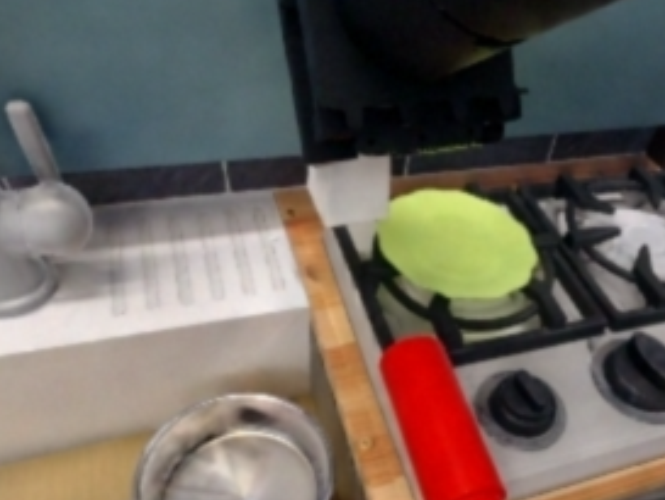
Query: Estimate how far from the lens the yellow-green plate seen at (x=434, y=257) is. (in m) A rough figure will do. Answer in a sentence.
Result: The yellow-green plate seen at (x=434, y=257) lies at roughly 0.34 metres from the camera.
Query: Which is closest to the camera between the red ketchup bottle seen at (x=454, y=462) and the tap lever seen at (x=69, y=215)? Answer in a sentence.
Result: Weighing the red ketchup bottle seen at (x=454, y=462) against the tap lever seen at (x=69, y=215) for camera distance, the nearer is the red ketchup bottle.
Query: Which is closer to the camera if you compare pixel (x=641, y=354) and pixel (x=503, y=145)? Answer in a sentence.
Result: Of pixel (x=641, y=354) and pixel (x=503, y=145), the shallower in depth is pixel (x=641, y=354).
Query: Distance from camera to pixel (x=74, y=154): does it exceed 0.6 metres?
Result: No
Query: How far is pixel (x=176, y=30) from me, looking through this camera? (in m) A rough figure will do. Tell me briefly.
Result: Pixel (x=176, y=30) has a depth from the camera of 0.31 metres.
Query: Find the depth of pixel (x=636, y=393). (in m) A rough figure will do. Tell me briefly.
Result: The picture puts pixel (x=636, y=393) at a depth of 0.28 metres.
Query: Guess how far pixel (x=215, y=96) is from the lens. (in m) A rough figure will do. Tell me briefly.
Result: The depth of pixel (x=215, y=96) is 0.35 metres.
Query: At what distance from the camera does pixel (x=283, y=471) appear? (in m) A rough figure will do. Tell me briefly.
Result: The picture puts pixel (x=283, y=471) at a depth of 0.32 metres.
